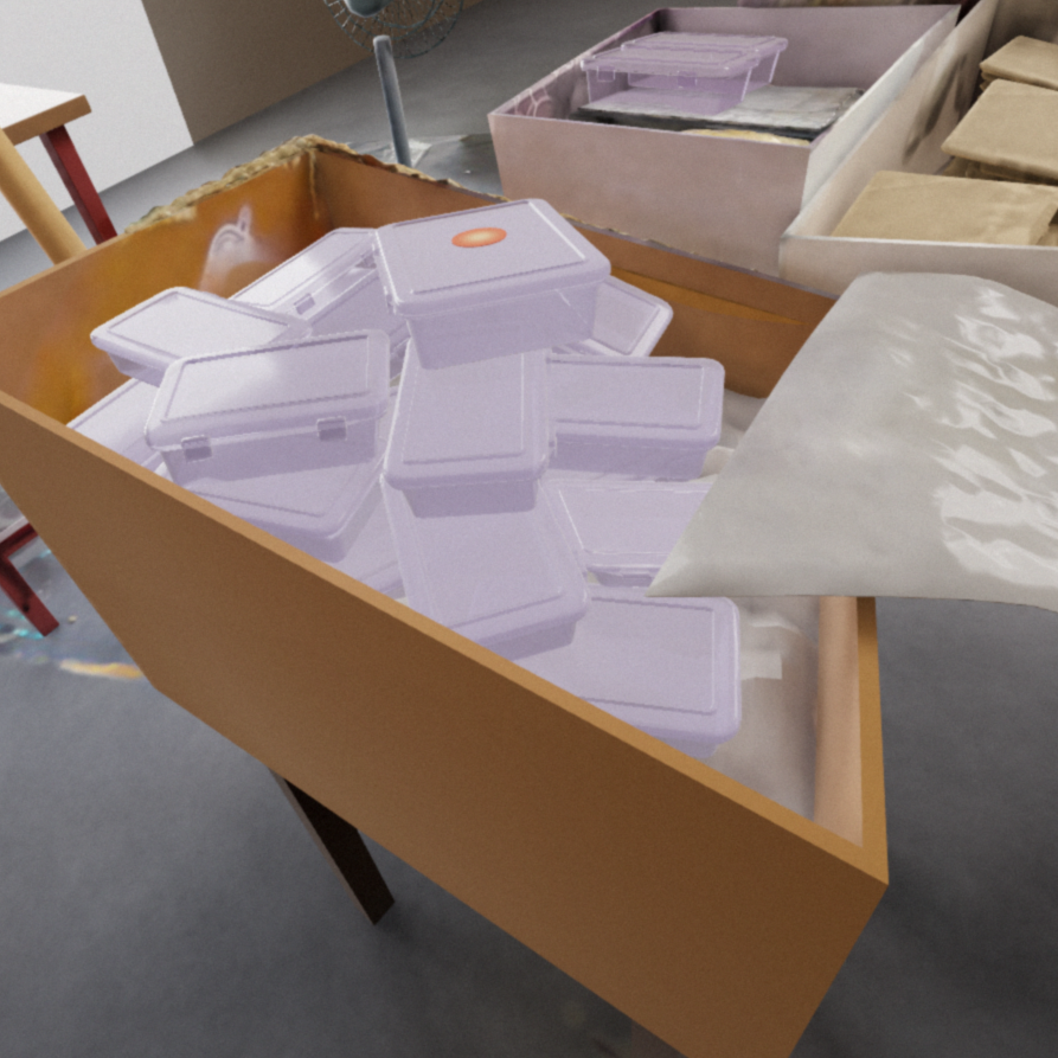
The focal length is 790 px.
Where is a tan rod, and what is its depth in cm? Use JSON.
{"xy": [42, 215], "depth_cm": 85.5}
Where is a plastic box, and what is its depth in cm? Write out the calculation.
Location: (199, 397)
Edges: (144, 427), (389, 392)
Size in pixels = √((389 - 144)² + (427 - 392)²) = 247 px
True size ≈ 11.0 cm
Distance = focal length · true size / size in pixels = 790 · 11.0 / 247 = 35.2 cm
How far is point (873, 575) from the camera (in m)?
0.252
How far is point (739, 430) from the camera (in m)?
0.453
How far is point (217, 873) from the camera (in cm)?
101.2
